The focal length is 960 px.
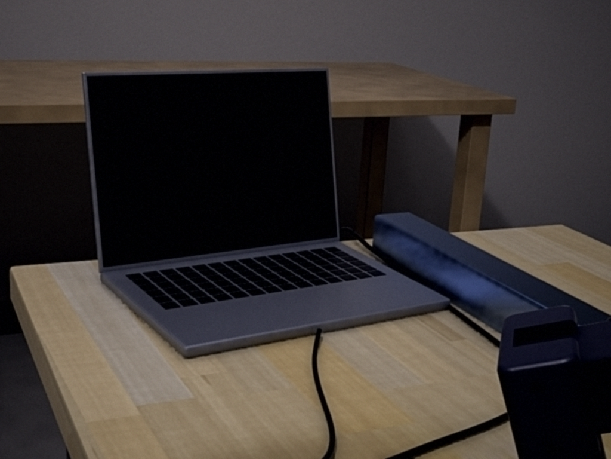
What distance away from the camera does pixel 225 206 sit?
1.08 metres

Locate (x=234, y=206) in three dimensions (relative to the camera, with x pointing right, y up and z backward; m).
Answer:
(-0.080, 0.026, -1.092)

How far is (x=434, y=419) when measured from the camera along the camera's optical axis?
2.520 ft

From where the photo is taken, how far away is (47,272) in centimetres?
103.5

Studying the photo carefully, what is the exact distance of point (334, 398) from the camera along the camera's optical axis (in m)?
0.79

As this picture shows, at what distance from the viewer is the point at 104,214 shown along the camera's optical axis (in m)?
1.01

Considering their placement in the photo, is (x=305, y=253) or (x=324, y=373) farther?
(x=305, y=253)

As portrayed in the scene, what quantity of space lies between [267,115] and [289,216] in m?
0.12

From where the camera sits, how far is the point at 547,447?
0.29 meters

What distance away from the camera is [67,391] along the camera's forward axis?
776 mm

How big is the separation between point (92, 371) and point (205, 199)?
0.31 m

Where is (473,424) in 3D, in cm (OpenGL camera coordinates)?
(13.3, -15.4, -76.4)

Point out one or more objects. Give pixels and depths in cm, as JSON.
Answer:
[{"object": "laptop", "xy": [237, 177], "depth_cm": 109.2}, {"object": "black cable", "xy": [480, 428], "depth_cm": 74.8}]

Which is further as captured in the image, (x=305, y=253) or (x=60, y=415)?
(x=305, y=253)

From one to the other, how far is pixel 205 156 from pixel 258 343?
27.2 centimetres

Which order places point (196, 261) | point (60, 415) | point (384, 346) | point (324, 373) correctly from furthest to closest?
1. point (196, 261)
2. point (384, 346)
3. point (324, 373)
4. point (60, 415)

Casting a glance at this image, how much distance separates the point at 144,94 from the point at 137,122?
3.1 centimetres

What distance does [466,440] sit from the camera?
0.74 metres
